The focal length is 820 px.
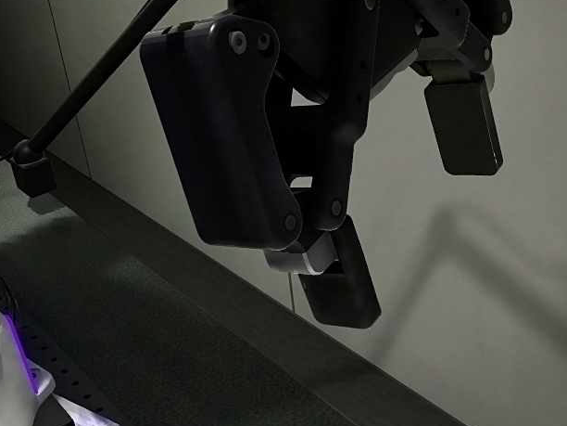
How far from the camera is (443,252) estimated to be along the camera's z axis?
1591mm

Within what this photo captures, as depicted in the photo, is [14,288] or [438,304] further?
[438,304]

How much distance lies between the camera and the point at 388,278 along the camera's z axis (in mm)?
1770

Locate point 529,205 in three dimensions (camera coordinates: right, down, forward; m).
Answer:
(0.411, -0.012, 1.368)

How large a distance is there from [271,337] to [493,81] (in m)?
1.842

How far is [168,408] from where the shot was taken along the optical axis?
74.7 centimetres

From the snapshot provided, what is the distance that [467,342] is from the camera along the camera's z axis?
1631 millimetres

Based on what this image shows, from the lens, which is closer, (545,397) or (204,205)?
(204,205)

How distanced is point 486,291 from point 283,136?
136.1cm

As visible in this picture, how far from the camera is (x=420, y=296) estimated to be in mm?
1702

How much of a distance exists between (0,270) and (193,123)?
867mm

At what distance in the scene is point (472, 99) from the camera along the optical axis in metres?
0.289

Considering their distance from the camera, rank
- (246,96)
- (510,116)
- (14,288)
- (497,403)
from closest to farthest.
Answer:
1. (246,96)
2. (14,288)
3. (510,116)
4. (497,403)

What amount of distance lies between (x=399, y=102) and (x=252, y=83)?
4.495 feet

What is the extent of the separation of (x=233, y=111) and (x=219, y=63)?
0.012 meters

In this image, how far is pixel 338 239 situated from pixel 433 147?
1.309m

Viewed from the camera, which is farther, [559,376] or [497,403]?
[497,403]

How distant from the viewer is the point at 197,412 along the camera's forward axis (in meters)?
0.738

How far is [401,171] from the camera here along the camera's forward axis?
1.603 meters

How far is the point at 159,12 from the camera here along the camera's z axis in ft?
3.177

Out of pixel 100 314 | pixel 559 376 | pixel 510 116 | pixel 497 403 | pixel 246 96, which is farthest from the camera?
pixel 497 403

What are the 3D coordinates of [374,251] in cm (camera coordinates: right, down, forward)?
(19.7, 8.4, 177.5)

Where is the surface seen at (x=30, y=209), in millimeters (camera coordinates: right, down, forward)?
(-351, -5, 1144)
